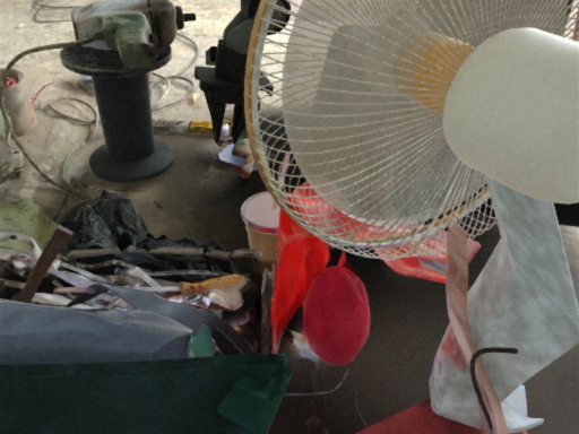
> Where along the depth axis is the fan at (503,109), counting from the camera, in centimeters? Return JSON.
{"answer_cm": 37.8}
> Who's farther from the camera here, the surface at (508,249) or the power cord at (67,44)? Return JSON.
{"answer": "power cord at (67,44)"}
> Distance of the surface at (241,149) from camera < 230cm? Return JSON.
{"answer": true}
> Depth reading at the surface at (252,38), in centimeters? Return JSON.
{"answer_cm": 41.0}
